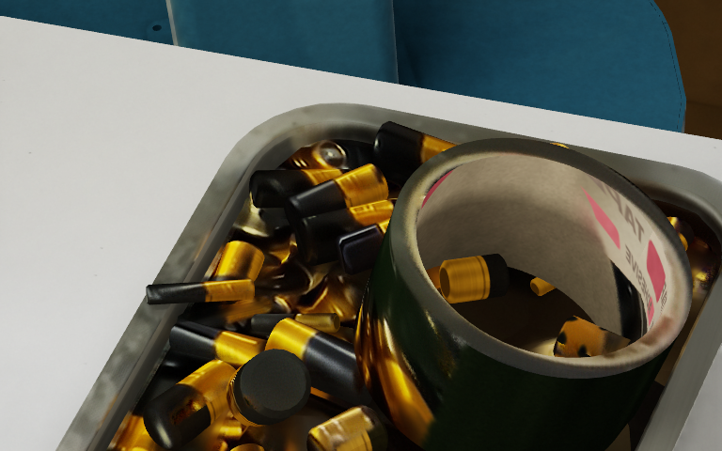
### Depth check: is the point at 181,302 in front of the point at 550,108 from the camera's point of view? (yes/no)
Yes.

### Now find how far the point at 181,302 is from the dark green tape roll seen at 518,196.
4.5 in.

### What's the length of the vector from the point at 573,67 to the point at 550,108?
1.8 in.

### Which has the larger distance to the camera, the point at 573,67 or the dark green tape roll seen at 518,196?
The point at 573,67.

